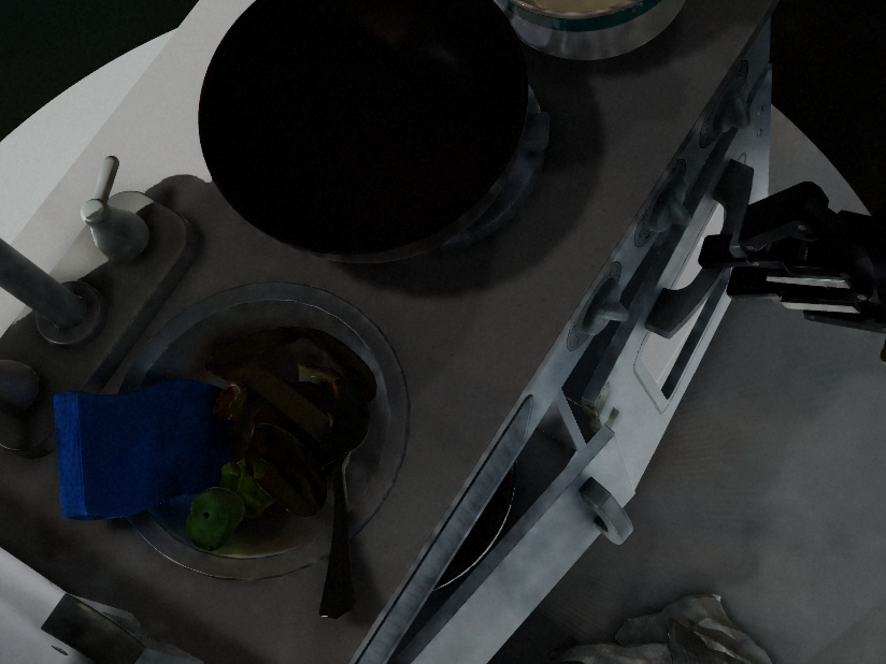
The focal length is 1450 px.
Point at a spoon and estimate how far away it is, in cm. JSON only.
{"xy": [346, 437], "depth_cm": 80.1}
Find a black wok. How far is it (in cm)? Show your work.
Location: (355, 104)
Endpoints: (199, 108), (527, 108)
Size in pixels = 527 - 199 = 328 px
Physical size ≈ 17.0 cm
Depth = focal length * physical size / size in pixels = 1450 * 17.0 / 328 = 75.2 cm
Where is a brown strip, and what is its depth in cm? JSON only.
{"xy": [268, 389], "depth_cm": 81.0}
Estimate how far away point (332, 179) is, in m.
0.797
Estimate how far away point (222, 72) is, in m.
0.763
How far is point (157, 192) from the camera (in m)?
0.835
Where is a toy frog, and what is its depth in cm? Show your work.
Location: (212, 530)
Endpoints: (193, 544), (240, 476)
Size in pixels = sqrt((240 - 193)^2 + (544 - 476)^2) = 83 px
Physical size ≈ 4.6 cm
Depth = focal length * physical size / size in pixels = 1450 * 4.6 / 83 = 80.4 cm
